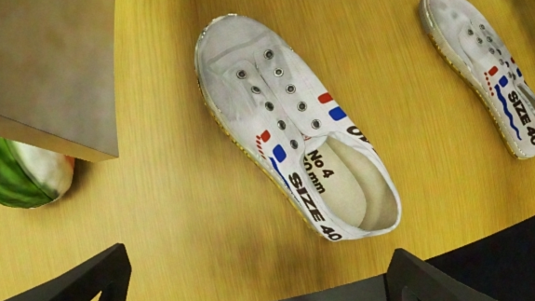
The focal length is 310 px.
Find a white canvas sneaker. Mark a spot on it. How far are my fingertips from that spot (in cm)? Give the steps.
Where the fingertips would meet: pixel (259, 263), depth ≈ 10.9 cm
White canvas sneaker: pixel (331, 173), depth ≈ 28.0 cm
Forward = object depth − fingertip depth = 28.0 − 10.9 = 17.1 cm
Right of the fingertips ≈ 6.4 cm
Down from the fingertips ≈ -3.4 cm
Total distance = √(forward² + right² + down²) = √(17.1² + 6.4² + (-3.4)²) = 18.6 cm
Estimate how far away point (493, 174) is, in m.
0.318
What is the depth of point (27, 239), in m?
0.275
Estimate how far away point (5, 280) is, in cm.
26.8
